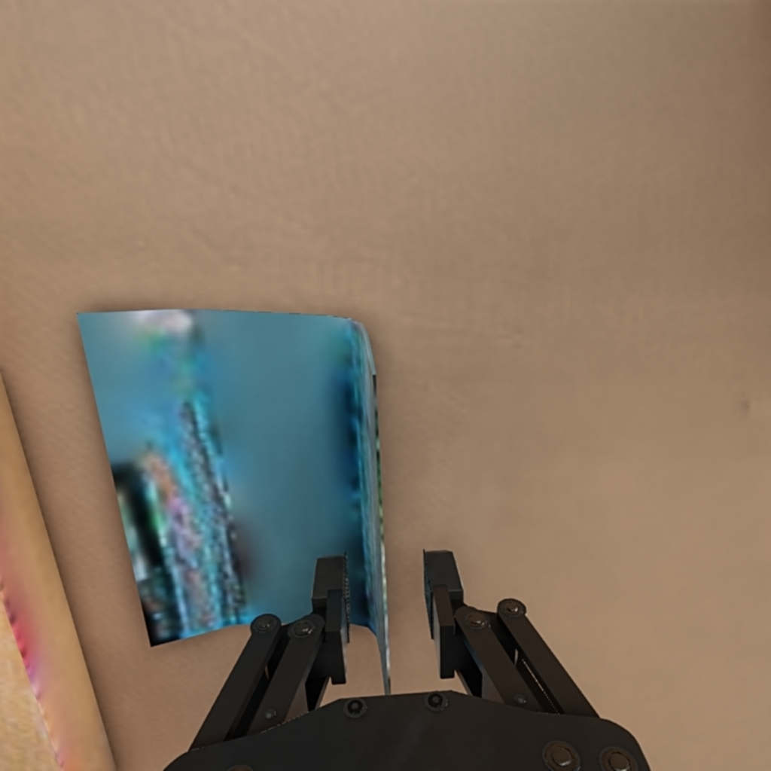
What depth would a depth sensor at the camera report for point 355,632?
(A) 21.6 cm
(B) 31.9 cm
(A)

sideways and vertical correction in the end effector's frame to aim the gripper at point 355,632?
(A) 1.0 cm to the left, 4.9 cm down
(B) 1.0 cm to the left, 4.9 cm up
(A)

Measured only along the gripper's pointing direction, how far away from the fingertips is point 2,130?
2.4 cm

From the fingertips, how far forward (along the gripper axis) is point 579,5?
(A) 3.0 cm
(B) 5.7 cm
(A)

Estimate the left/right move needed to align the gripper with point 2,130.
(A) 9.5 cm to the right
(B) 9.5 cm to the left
(B)

